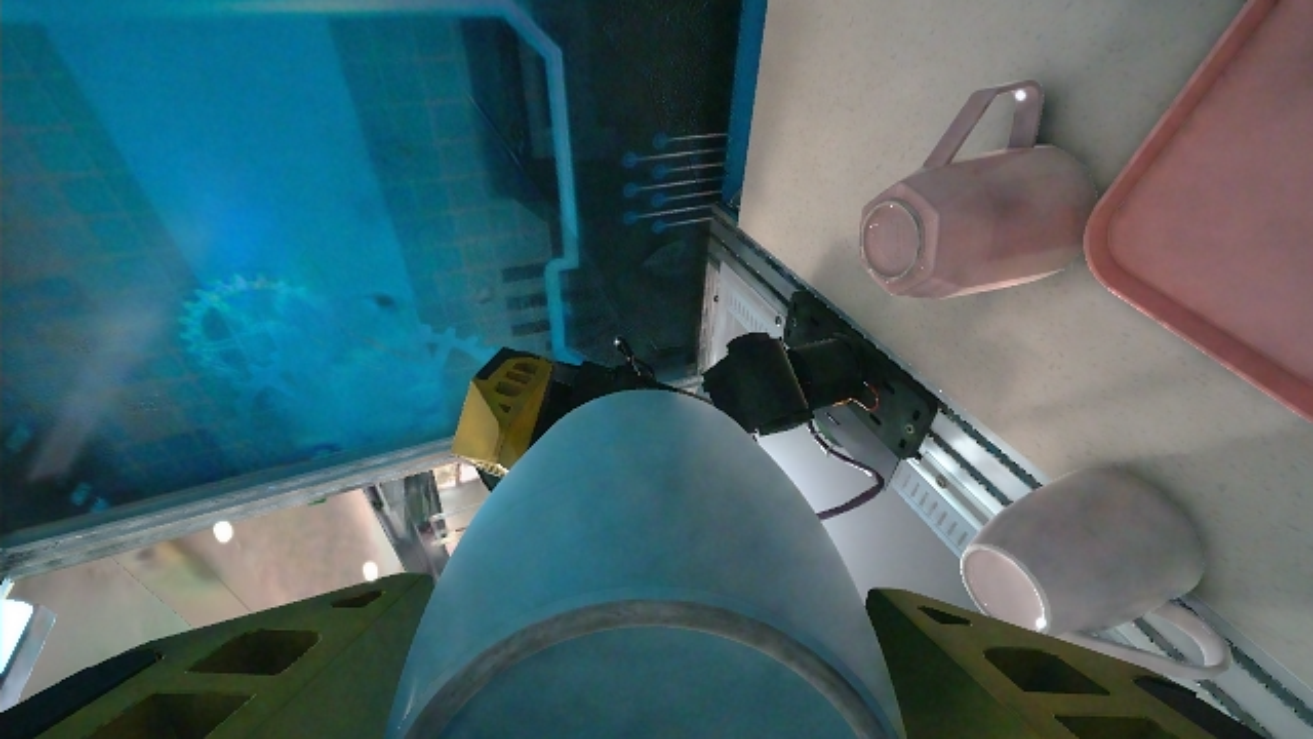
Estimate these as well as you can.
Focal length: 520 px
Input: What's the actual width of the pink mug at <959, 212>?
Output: That'd be about 12.2 cm.
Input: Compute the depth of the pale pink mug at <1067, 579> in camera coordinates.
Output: The depth is 27.1 cm.
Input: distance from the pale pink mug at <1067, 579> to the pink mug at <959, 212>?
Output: Close to 19.8 cm.
